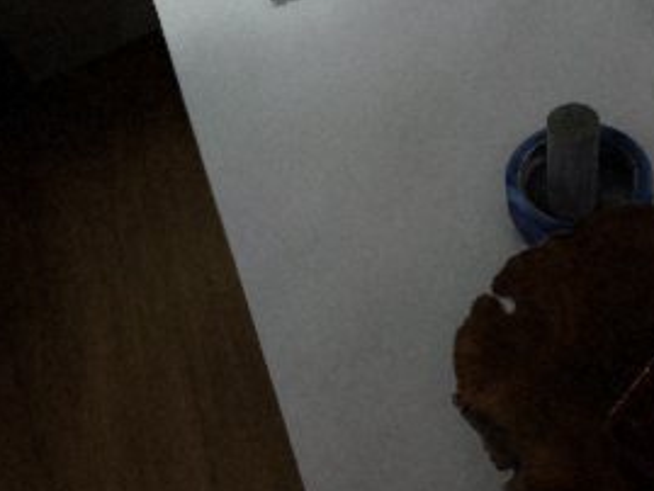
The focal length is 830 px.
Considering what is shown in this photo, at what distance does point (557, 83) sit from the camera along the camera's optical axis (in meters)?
0.62

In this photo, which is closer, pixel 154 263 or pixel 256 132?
pixel 256 132

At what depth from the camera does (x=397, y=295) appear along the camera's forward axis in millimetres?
547

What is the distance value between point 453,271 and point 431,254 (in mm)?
21

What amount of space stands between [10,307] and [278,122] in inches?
43.01

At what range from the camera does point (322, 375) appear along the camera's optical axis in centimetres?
52.8

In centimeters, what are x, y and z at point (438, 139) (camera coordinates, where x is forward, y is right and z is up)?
(61.3, 8.4, 7.9)

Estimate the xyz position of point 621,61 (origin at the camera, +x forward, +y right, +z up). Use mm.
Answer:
(614, 225, 141)

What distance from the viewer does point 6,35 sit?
1.81 meters

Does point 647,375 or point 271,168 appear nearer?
point 647,375

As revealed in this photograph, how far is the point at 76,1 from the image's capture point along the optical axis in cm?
181.3

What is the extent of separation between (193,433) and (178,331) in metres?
0.20

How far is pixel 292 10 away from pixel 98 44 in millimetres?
1290

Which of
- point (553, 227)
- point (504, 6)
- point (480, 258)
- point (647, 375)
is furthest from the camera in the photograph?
point (504, 6)

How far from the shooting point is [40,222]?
1.70 meters

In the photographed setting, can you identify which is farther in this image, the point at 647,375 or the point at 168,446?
the point at 168,446

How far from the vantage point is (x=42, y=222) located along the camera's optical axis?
1.69 m

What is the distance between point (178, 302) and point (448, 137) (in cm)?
97.8

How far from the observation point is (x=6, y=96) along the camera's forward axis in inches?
72.94

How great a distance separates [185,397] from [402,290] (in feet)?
3.02

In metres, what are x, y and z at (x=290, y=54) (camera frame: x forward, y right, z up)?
(0.702, -0.030, 0.160)

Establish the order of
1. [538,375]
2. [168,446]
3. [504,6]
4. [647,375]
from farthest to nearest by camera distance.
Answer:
1. [168,446]
2. [504,6]
3. [538,375]
4. [647,375]

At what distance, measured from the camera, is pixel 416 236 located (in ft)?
1.87
